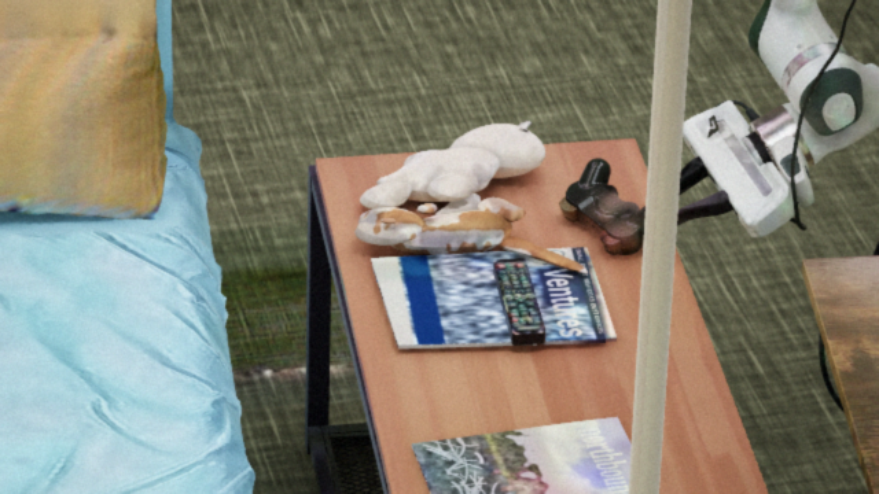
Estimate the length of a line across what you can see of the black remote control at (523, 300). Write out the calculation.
Real span ≈ 4.7 cm
Endpoints: (502, 306), (536, 297)
Span in the image = sqrt((536 - 502)^2 + (306 - 297)^2) = 35 px
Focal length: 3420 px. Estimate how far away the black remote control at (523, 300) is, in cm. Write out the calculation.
Distance from the camera = focal length * real span / span in the image = 3420 * 4.7 / 35 = 459.3 cm
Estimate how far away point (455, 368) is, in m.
4.233
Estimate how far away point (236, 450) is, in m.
4.169
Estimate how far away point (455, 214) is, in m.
4.429
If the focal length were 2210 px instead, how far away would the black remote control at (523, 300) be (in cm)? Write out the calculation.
Distance from the camera = focal length * real span / span in the image = 2210 * 4.7 / 35 = 296.8 cm
